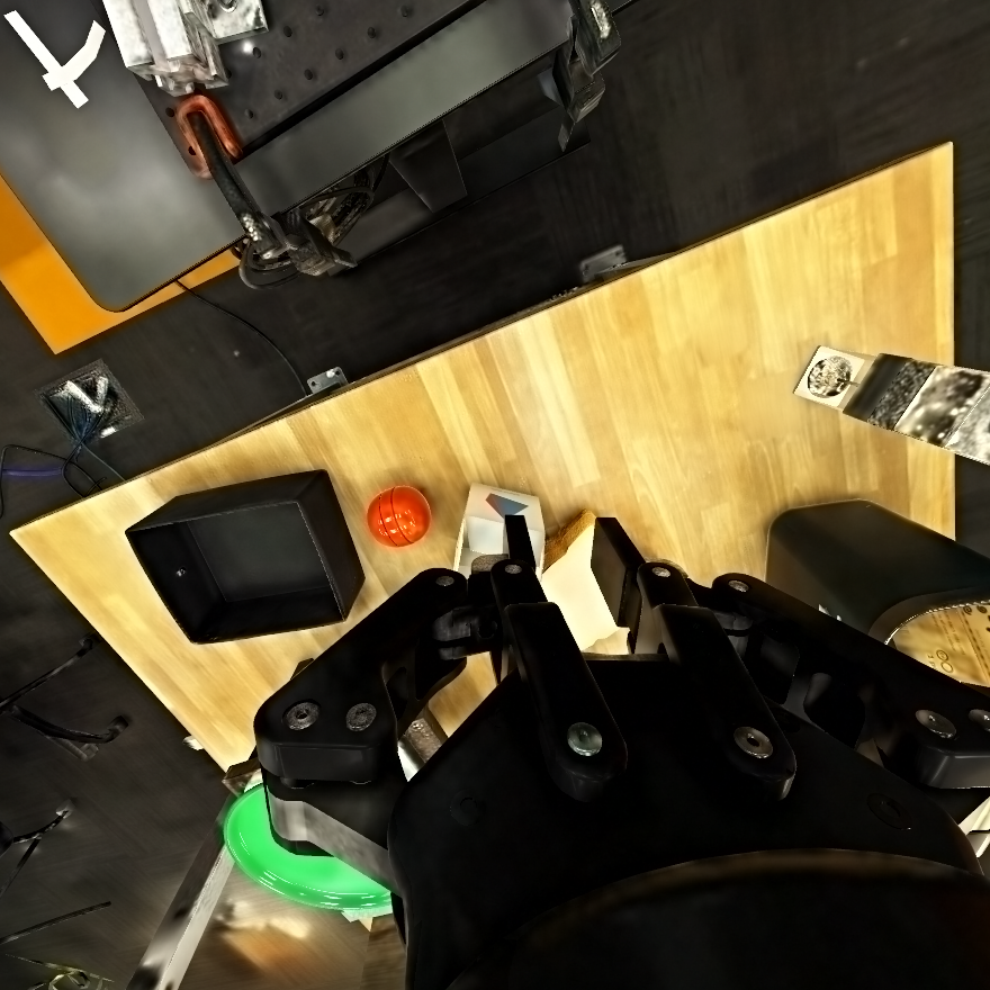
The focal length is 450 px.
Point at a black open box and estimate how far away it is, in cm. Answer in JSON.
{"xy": [223, 568], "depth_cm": 48.4}
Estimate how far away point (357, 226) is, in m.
0.918
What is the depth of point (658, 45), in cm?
86.7
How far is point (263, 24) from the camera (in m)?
0.298
